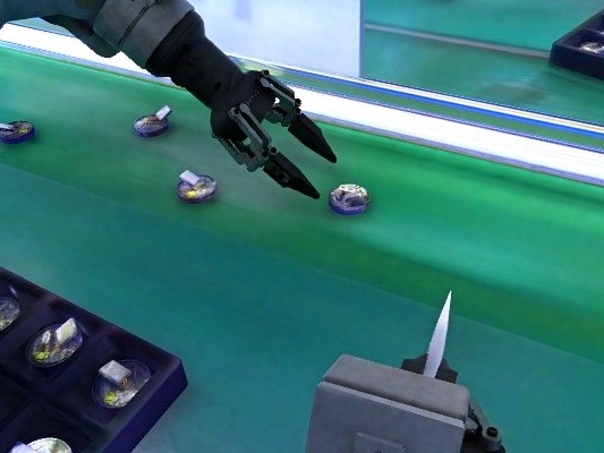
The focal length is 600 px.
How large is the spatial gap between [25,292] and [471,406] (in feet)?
1.221

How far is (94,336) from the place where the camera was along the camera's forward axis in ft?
1.519

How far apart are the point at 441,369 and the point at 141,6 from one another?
1.254 ft

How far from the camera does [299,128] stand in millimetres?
613

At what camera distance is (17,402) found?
1.455 feet

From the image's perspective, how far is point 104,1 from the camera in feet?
1.728

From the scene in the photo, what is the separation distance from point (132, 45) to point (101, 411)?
305mm

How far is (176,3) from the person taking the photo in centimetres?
52.6

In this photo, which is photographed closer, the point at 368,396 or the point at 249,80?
the point at 368,396

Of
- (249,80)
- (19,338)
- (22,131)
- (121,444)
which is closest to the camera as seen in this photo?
(121,444)

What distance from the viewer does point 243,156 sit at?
55.4cm

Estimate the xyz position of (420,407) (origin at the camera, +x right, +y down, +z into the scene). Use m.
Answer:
(0.033, 0.050, 0.166)

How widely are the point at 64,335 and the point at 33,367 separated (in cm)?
3.1

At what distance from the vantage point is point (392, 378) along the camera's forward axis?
0.179 meters

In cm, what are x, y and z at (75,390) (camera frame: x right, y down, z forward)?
(-16.8, 12.1, 44.9)

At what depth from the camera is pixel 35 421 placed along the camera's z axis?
1.413 feet

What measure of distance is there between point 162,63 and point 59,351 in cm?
25.7

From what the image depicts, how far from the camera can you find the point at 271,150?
552 millimetres

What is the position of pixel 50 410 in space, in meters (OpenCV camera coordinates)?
(-0.178, 0.130, 0.429)

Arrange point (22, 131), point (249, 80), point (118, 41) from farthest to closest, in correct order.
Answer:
1. point (22, 131)
2. point (249, 80)
3. point (118, 41)

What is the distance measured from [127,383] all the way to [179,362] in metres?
0.042

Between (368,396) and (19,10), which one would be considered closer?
(368,396)
